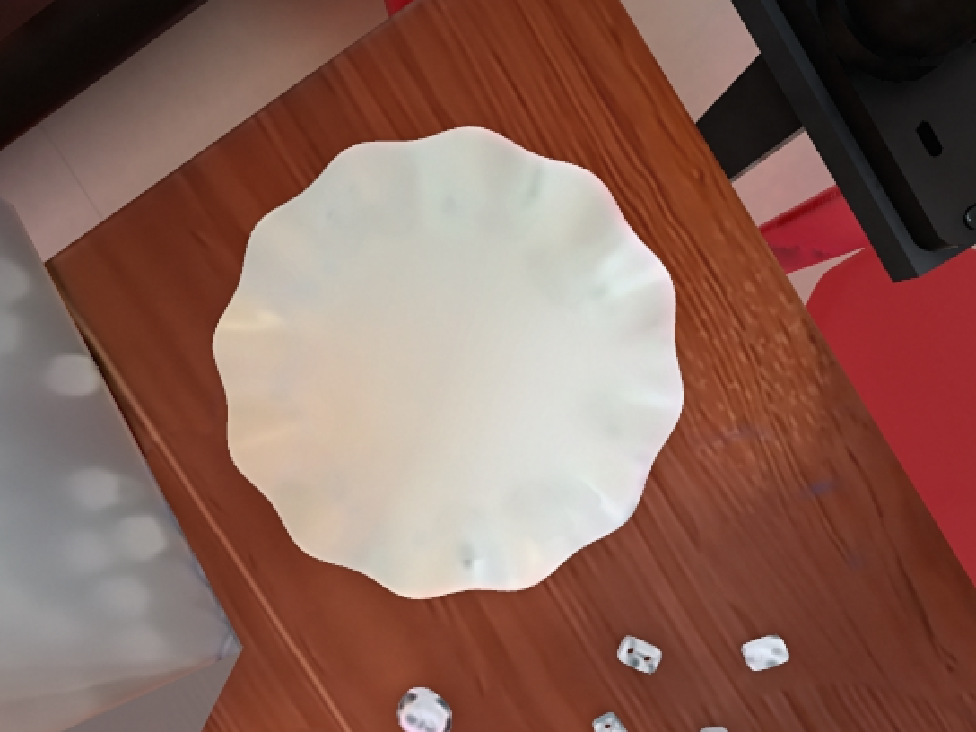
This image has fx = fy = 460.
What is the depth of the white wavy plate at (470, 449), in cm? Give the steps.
Physical size ≈ 19.0 cm
Edge pixels: (363, 574), (535, 154)
Size in the image = √((535 − 363)² + (574 − 154)²) = 454 px
Depth = focal length × physical size / size in the image = 460 × 19.0 / 454 = 19.3 cm
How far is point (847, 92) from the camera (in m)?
0.187
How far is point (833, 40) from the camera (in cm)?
18.2
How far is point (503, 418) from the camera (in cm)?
20.8
